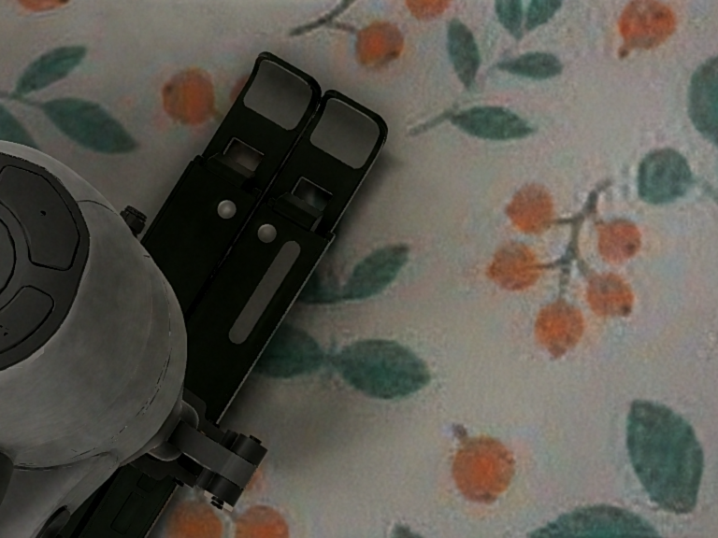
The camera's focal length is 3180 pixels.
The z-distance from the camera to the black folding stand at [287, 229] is 1.24 m.
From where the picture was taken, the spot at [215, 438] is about 1.19 m away.
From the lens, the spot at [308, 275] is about 1.24 m away.
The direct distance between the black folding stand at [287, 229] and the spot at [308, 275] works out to 0.02 m.
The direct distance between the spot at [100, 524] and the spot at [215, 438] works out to 0.07 m.
